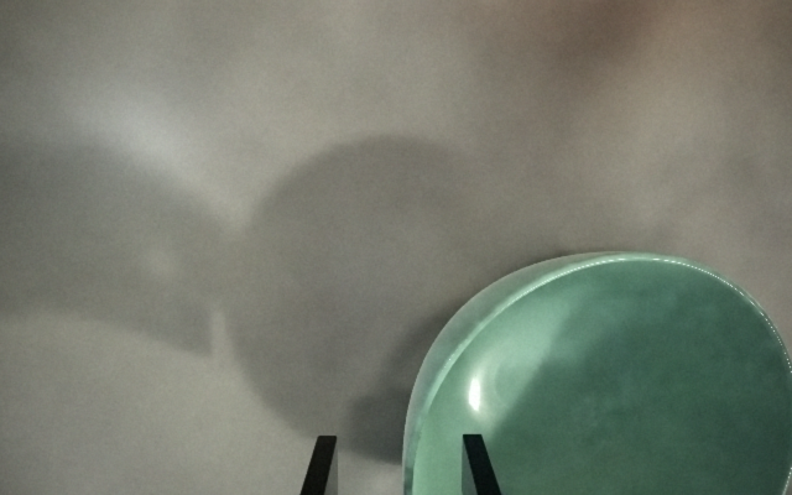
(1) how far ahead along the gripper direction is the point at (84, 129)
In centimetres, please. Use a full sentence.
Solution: For the fingertips to be even with the point at (84, 129), the arm must advance 3.7 cm.
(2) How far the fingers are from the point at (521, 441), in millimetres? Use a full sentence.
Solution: The Euclidean distance from the gripper fingertips to the point at (521, 441) is 95 mm.
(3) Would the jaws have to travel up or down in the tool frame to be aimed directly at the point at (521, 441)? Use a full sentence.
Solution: In the gripper frame, pointing straight at the point at (521, 441) requires the gripper to move down.
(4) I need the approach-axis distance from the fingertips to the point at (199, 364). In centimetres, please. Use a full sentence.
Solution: Ignoring sideways offset, the point at (199, 364) is ahead of the fingertips along the gripper's pointing direction by 4.6 cm.
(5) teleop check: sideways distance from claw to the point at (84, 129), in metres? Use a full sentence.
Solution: The sideways correction needed to align the end effector with the point at (84, 129) is 0.128 m to the left.
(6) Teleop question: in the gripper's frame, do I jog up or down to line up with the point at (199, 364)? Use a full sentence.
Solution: In the gripper's frame, the vertical direction toward the point at (199, 364) is up.
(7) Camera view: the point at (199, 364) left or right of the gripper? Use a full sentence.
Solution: The point at (199, 364) lies to the gripper's left.
